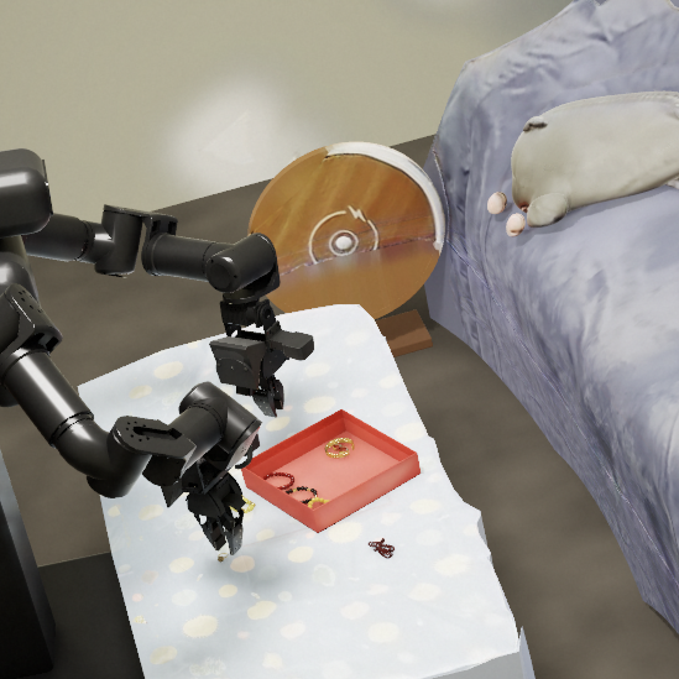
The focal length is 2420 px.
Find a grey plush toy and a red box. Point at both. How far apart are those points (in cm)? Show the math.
Grey plush toy: at (567, 179), depth: about 520.3 cm
Red box: at (384, 470), depth: about 439.0 cm
Difference across the image: about 70.8 cm
Depth difference = 520.3 - 439.0 = 81.3 cm
Total distance = sqrt(difference across the image^2 + depth difference^2) = sqrt(70.8^2 + 81.3^2) = 107.8 cm
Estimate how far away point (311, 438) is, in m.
4.575
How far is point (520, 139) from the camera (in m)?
5.314
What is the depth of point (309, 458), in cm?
456.3
